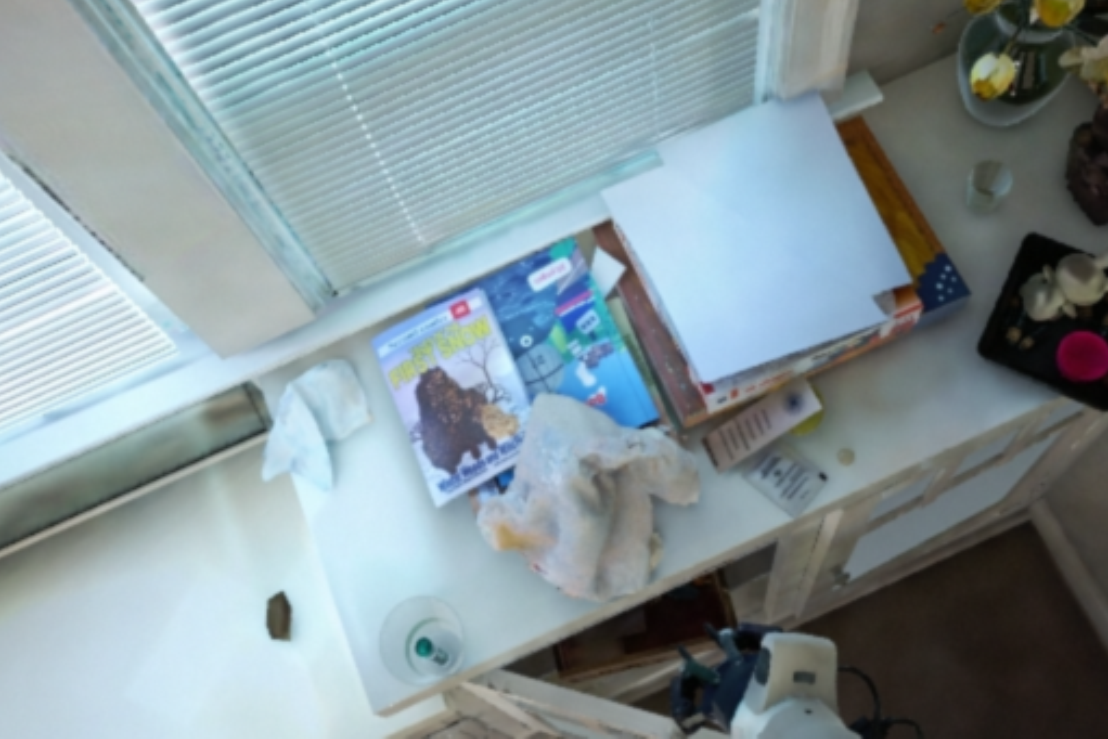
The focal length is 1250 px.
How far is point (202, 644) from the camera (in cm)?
168.5
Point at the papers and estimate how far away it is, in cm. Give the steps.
Position in the image: (738, 254)
Opposite edges: (657, 290), (864, 188)
Size in pixels = √((864 − 657)² + (290 − 188)²) = 231 px
Physical size ≈ 27.1 cm
Distance = focal length × physical size ÷ size in pixels = 1250 × 27.1 ÷ 231 = 146.6 cm
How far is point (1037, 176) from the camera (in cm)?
156.6
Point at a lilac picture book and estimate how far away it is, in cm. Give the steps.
Position in the image: (469, 369)
Opposite edges: (402, 420), (517, 372)
Size in pixels = √((517 − 402)² + (420 − 372)²) = 125 px
Physical size ≈ 15.2 cm
Distance = focal length × physical size ÷ size in pixels = 1250 × 15.2 ÷ 125 = 152.0 cm
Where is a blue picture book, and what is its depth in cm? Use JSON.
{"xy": [580, 352], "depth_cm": 148.8}
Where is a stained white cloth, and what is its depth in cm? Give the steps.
Position in the image: (614, 473)
Opposite edges: (551, 582), (627, 427)
Size in pixels = √((627 − 551)² + (582 − 427)²) = 173 px
Physical size ≈ 19.1 cm
Distance = focal length × physical size ÷ size in pixels = 1250 × 19.1 ÷ 173 = 138.0 cm
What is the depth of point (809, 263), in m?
1.430
